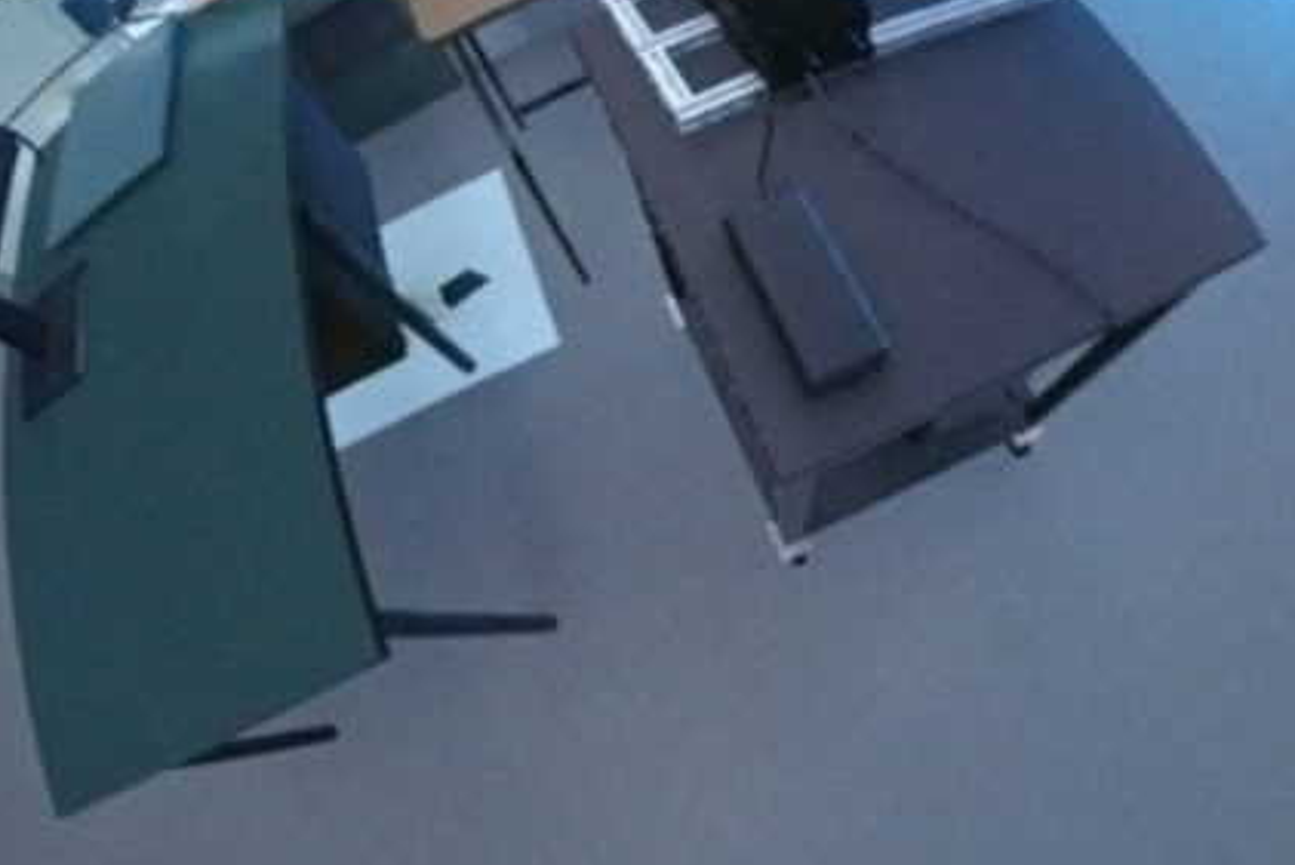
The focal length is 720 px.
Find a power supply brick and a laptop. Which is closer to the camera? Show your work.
Power supply brick: at (779, 253), depth ≈ 47.2 cm
Laptop: at (112, 143), depth ≈ 73.7 cm
Depths: 47.2 < 73.7
Answer: power supply brick
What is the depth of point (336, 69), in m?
1.27
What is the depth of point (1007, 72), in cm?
54.9
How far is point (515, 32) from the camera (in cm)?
143.7
